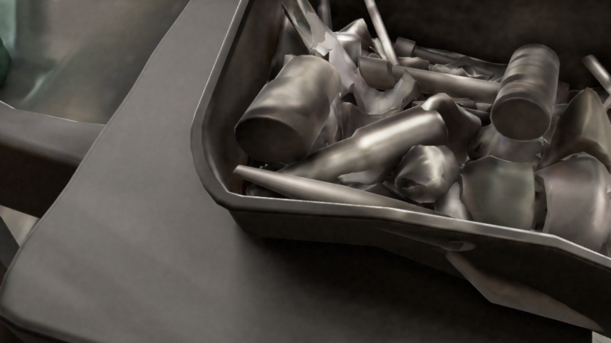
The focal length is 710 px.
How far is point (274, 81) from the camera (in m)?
0.20
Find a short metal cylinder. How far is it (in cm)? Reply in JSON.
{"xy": [292, 109], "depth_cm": 19.4}
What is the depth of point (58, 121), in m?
0.33
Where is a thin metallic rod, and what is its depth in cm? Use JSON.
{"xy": [386, 50], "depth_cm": 24.0}
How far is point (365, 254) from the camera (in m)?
0.22
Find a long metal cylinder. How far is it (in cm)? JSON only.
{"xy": [382, 80], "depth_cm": 22.6}
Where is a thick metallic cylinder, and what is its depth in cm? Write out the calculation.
Pixel: (513, 104)
Opposite edges: (498, 86), (556, 98)
Size in pixels = sqrt((556 - 498)^2 + (98 - 86)^2) = 59 px
True size ≈ 1.6 cm
Distance = focal length * true size / size in pixels = 710 * 1.6 / 59 = 19.3 cm
